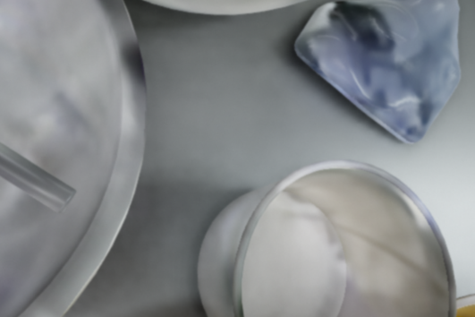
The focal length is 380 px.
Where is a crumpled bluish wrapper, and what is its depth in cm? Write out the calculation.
Pixel: (406, 90)
Edge pixels: (344, 0), (456, 86)
Apparent span = sqrt((456 - 344)**2 + (86 - 0)**2) = 141 px
Real span ~ 11.8 cm
Depth = focal length * real span / apparent span = 380 * 11.8 / 141 = 31.8 cm
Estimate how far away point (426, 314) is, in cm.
20.5
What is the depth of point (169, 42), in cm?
27.7
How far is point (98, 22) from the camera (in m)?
0.180
